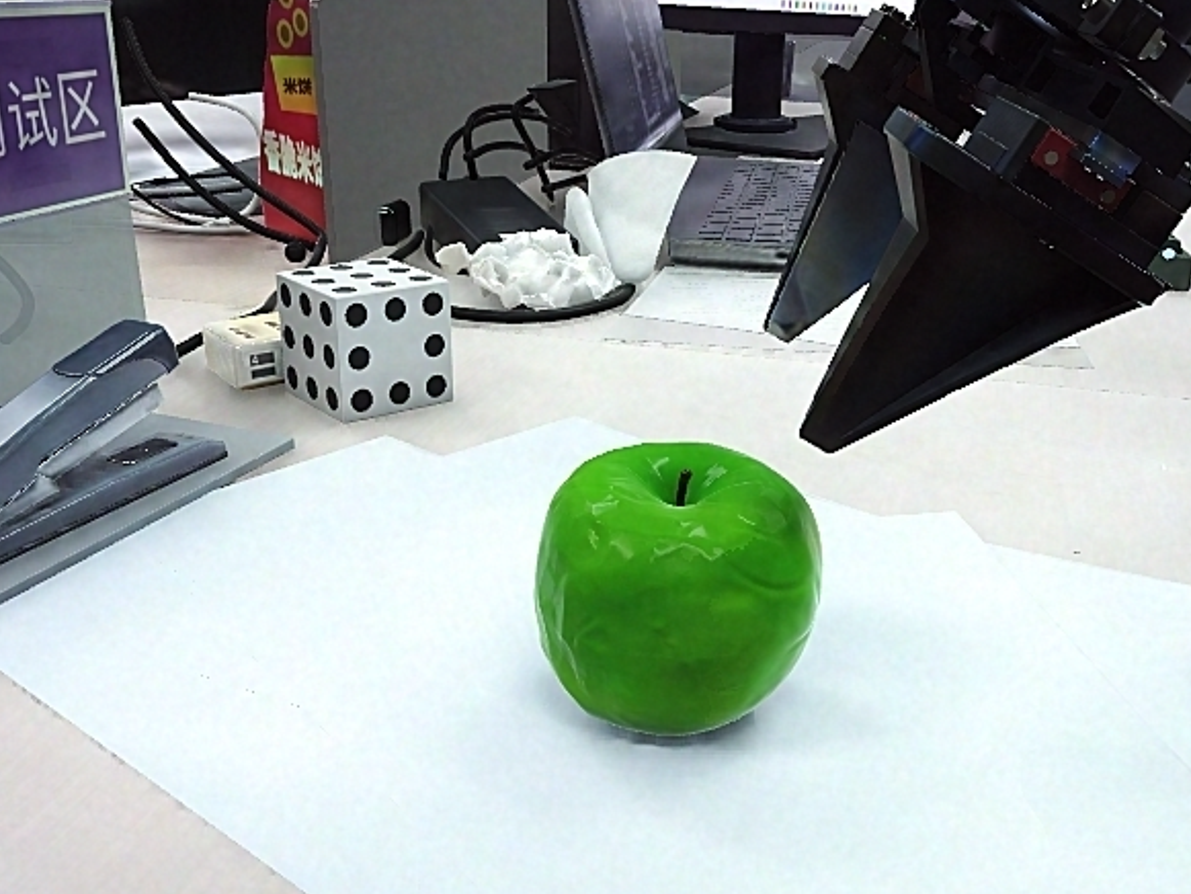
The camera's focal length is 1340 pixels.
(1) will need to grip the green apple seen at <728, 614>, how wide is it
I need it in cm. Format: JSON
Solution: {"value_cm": 7.6}
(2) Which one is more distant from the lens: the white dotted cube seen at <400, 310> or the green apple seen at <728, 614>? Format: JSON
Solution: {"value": "white dotted cube"}
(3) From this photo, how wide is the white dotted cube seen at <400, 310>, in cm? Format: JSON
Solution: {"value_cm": 7.9}
